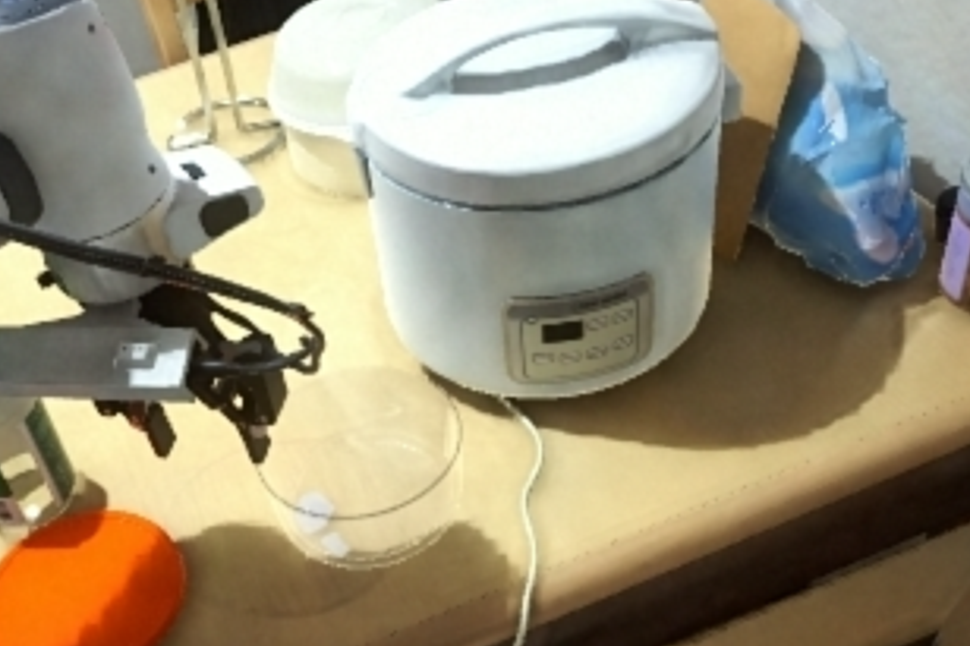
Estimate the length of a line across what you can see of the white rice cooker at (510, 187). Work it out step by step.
Physical size ≈ 25.2 cm
Edge pixels: (362, 187), (714, 187)
Size in pixels = 714 − 362 = 352 px
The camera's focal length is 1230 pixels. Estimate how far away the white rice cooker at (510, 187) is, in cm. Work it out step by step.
Distance = focal length × physical size ÷ size in pixels = 1230 × 25.2 ÷ 352 = 88.1 cm
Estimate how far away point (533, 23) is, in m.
0.857
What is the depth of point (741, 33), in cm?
98.6
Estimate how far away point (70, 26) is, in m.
0.612
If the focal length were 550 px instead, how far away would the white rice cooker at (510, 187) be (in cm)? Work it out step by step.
Distance = focal length × physical size ÷ size in pixels = 550 × 25.2 ÷ 352 = 39.4 cm
